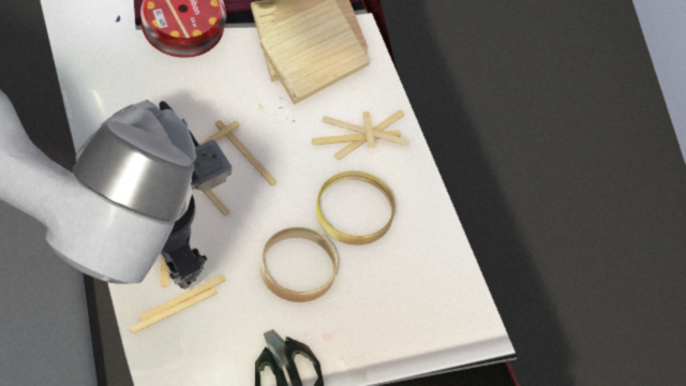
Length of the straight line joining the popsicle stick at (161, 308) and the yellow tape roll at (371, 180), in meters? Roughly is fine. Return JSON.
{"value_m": 0.3}
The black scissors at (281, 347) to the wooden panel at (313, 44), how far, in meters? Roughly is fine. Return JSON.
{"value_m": 0.4}
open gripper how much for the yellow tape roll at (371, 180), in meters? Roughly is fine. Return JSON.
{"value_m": 0.1}
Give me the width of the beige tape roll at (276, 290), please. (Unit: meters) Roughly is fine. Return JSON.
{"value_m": 0.1}
